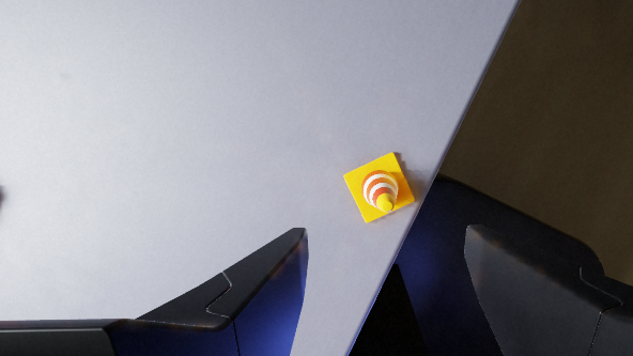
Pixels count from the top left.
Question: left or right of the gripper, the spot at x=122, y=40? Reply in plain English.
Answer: In this image, the spot at x=122, y=40 sits on the gripper's left.

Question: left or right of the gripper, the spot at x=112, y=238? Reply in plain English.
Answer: In this image, the spot at x=112, y=238 sits on the gripper's left.

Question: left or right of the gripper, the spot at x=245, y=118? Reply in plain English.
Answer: In this image, the spot at x=245, y=118 sits on the gripper's left.

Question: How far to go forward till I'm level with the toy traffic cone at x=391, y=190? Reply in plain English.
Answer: Along the tool axis, the toy traffic cone at x=391, y=190 sits beyond the tool tip by 4.7 cm.

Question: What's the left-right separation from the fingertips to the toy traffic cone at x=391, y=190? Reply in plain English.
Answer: Taken left-right from the claw, the toy traffic cone at x=391, y=190 is located 0.7 cm to the right.

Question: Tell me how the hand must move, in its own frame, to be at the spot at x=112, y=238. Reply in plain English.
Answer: Measured from the fingertips in the gripper's frame, the spot at x=112, y=238 lies 13.7 cm to the left, 3.6 cm down and 7.2 cm forward.

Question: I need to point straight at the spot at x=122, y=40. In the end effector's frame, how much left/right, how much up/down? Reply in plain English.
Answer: The alignment correction needed for the spot at x=122, y=40 in the gripper frame is 11.9 cm to the left and 6.0 cm up.

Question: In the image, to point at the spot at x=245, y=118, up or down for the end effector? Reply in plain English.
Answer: In my own camera frame, to point at the spot at x=245, y=118 I have to go up.

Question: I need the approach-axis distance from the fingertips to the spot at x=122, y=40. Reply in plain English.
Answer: The remaining forward travel before the fingers are even with the spot at x=122, y=40 is 9.0 cm.

